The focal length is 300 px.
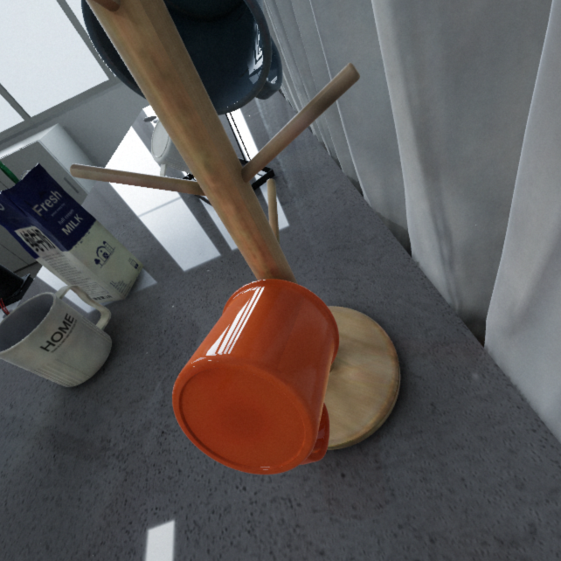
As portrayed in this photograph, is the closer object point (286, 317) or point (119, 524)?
point (286, 317)

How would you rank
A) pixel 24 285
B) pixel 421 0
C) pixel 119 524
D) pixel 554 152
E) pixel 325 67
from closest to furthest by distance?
pixel 554 152, pixel 421 0, pixel 119 524, pixel 325 67, pixel 24 285

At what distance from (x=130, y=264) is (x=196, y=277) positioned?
13.0 centimetres

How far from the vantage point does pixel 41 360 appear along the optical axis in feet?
1.097

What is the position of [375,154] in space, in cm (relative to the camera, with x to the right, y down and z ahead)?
(11.2, -15.0, 34.1)

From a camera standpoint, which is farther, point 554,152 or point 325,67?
point 325,67

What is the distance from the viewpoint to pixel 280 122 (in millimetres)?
744

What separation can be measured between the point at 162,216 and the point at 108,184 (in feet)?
1.358

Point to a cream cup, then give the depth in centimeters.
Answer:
[67, 351], 34.9 centimeters

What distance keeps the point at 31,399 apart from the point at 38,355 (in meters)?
0.114

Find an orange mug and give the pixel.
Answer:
[259, 398]

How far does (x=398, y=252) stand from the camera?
0.341m

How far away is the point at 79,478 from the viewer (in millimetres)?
300

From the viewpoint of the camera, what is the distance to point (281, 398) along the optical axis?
117 mm

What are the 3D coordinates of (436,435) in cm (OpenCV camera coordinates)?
(11.5, 11.3, 22.1)

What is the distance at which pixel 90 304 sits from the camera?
415 mm

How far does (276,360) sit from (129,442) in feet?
0.894

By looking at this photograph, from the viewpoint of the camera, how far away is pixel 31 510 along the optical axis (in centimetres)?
29.6

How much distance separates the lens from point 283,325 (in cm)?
13.7
